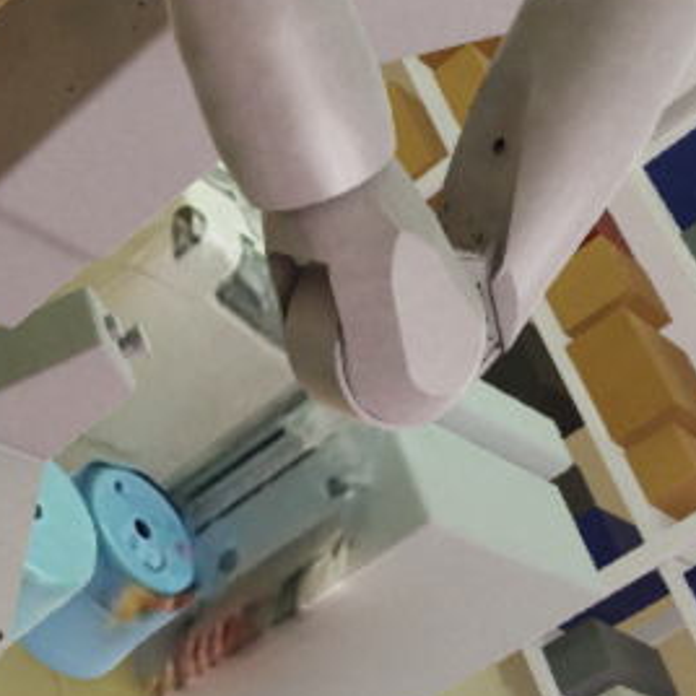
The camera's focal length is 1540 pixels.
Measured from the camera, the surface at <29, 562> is 2.01 m away.
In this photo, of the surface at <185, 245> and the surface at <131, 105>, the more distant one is the surface at <185, 245>.
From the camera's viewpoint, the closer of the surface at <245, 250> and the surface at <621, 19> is the surface at <621, 19>.
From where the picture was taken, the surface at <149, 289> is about 2.17 m away.
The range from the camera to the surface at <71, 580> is 2.06 m.
